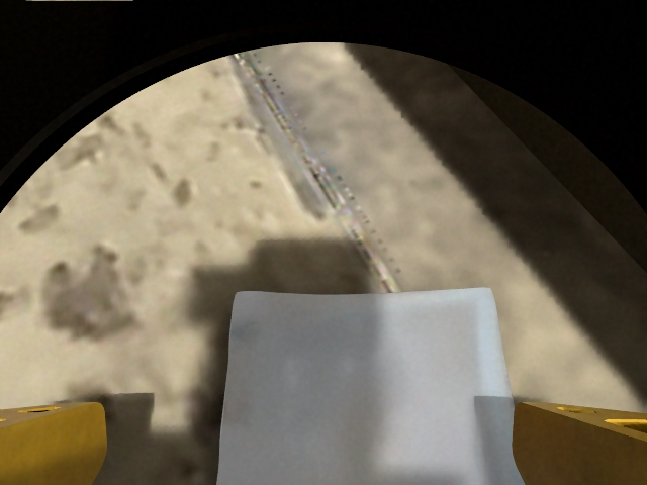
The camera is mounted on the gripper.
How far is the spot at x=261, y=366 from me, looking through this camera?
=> Approx. 0.120 m.
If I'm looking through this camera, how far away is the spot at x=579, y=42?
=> Approx. 0.015 m.
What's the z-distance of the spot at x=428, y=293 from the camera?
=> Approx. 0.127 m.
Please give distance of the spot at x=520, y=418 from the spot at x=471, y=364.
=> Approx. 0.029 m.
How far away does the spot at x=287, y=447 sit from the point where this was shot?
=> Approx. 0.112 m.
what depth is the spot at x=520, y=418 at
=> Approx. 0.088 m.
